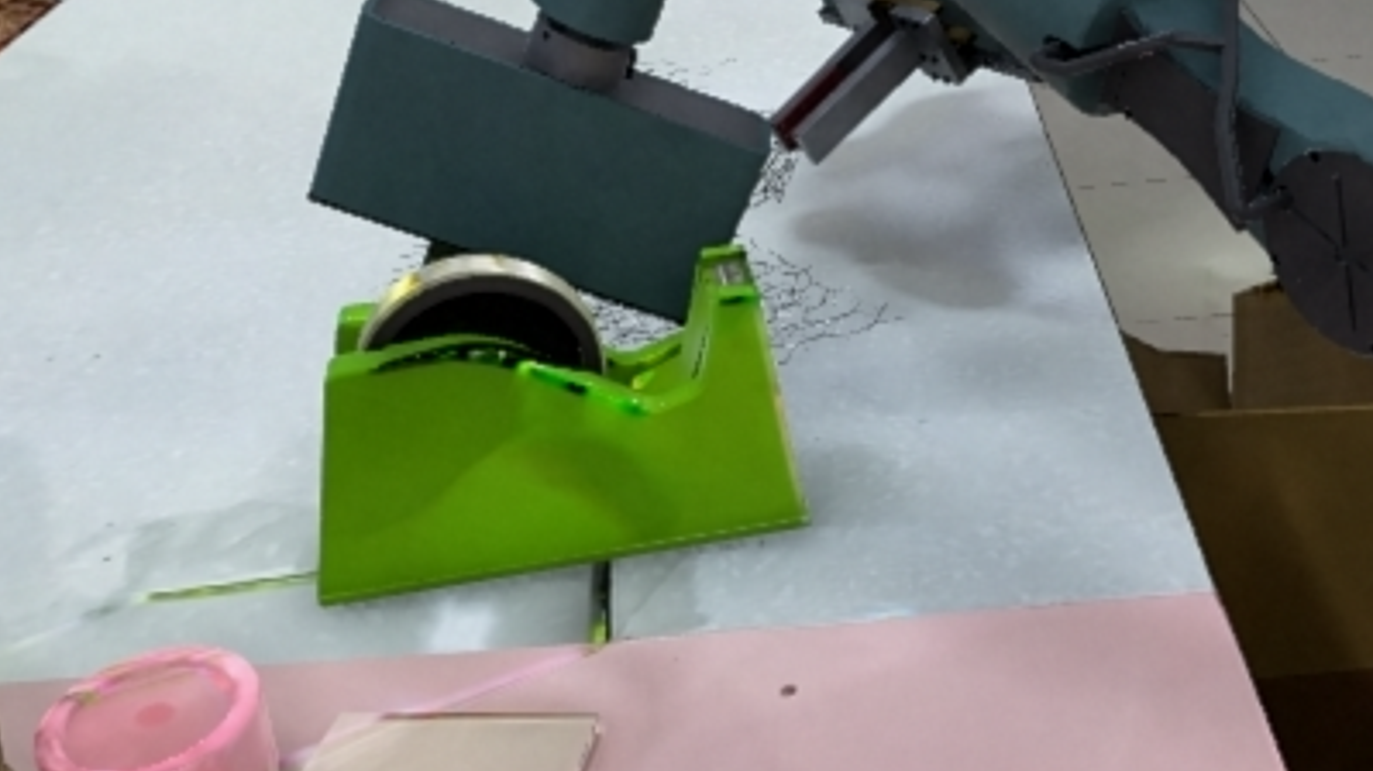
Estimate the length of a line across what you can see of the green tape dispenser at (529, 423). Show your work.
True size ≈ 15.2 cm
Edges: (320, 458), (776, 383)
Apparent size = √((776 - 320)² + (458 - 383)²) = 462 px
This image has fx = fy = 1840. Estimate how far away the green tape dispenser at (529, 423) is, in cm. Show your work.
Depth = focal length · true size / apparent size = 1840 · 15.2 / 462 = 60.5 cm
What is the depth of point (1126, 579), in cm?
58.2
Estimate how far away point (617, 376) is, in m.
0.650
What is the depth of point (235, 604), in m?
0.630
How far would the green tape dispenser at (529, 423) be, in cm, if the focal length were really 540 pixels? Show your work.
Depth = focal length · true size / apparent size = 540 · 15.2 / 462 = 17.8 cm
